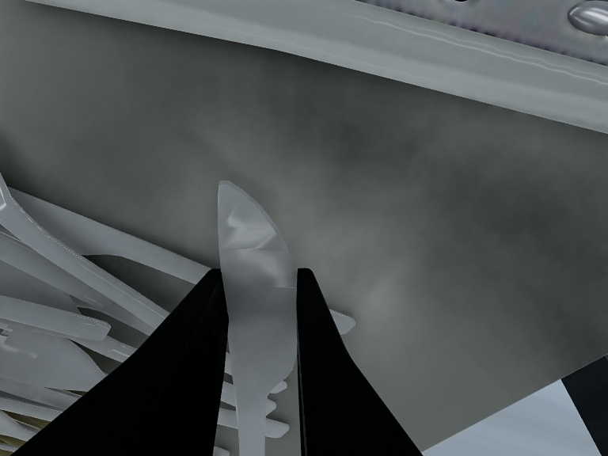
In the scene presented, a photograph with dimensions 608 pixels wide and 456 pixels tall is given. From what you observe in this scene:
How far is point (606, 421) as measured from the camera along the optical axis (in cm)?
34.1

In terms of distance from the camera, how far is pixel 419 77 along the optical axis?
7.6cm

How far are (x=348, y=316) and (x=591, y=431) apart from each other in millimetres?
334

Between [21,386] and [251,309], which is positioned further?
[21,386]

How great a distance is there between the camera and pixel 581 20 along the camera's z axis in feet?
0.233

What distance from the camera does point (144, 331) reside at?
151 millimetres

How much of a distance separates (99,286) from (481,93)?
0.119 meters

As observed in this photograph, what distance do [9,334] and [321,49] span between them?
141 millimetres

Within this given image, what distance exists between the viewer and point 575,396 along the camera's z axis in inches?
14.53

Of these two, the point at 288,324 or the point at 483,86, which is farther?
the point at 288,324

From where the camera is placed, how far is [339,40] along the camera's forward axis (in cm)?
7.2

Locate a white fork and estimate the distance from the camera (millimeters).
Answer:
(93,328), 135 millimeters

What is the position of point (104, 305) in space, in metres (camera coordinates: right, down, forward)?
(-0.067, 0.026, 0.137)

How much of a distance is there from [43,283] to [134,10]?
99 millimetres

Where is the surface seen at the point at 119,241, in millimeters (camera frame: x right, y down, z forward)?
(-56, 4, 123)

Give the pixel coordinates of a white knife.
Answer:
(252, 316)

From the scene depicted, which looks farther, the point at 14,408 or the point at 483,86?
the point at 14,408

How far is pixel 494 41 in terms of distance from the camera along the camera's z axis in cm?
7.3

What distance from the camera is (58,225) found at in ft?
0.387
